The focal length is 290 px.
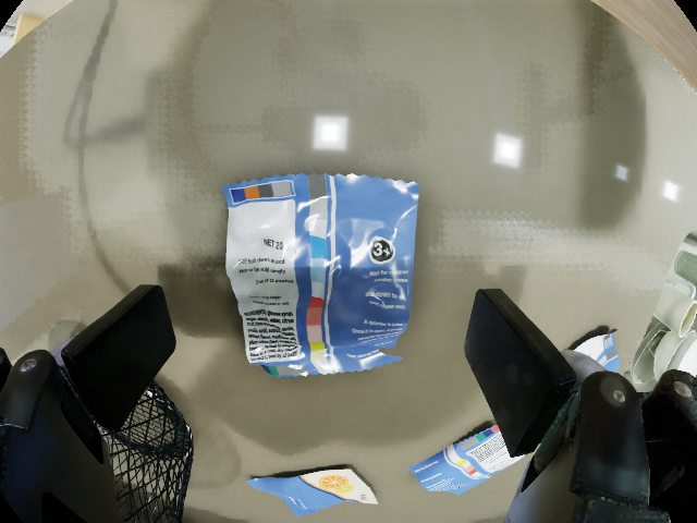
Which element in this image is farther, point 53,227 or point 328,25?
point 53,227

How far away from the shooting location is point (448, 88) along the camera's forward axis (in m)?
0.083

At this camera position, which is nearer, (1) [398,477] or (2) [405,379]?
(2) [405,379]

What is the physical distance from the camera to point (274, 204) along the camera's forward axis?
0.302 ft

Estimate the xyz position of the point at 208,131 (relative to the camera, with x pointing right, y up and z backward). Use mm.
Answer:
(-51, 47, -88)

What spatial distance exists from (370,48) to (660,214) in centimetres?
18.1

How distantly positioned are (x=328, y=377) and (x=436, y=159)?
0.338 ft

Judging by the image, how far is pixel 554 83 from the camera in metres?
0.079

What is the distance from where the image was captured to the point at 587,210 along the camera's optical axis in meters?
0.097

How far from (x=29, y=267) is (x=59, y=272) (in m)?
0.045

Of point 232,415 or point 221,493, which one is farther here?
point 221,493

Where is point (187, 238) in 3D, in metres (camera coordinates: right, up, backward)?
(-0.064, 0.009, -0.102)

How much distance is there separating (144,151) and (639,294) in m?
0.273

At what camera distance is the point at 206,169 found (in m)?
0.093

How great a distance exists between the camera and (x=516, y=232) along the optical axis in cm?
10.1

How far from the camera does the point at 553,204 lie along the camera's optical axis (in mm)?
97

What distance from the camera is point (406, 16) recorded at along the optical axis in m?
0.074

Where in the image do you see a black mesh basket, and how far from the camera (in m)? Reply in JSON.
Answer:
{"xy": [169, 406], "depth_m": 0.135}
